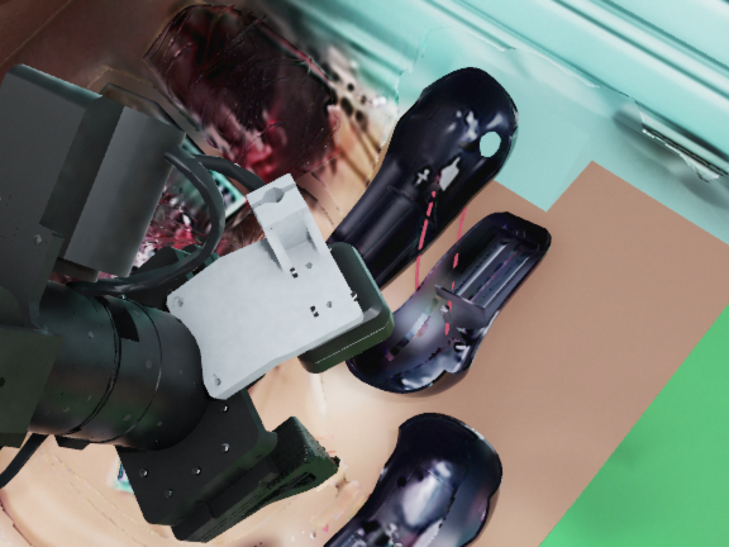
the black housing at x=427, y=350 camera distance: 86.5 centimeters
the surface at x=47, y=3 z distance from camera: 98.7 centimeters
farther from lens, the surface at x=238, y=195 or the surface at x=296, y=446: the surface at x=238, y=195
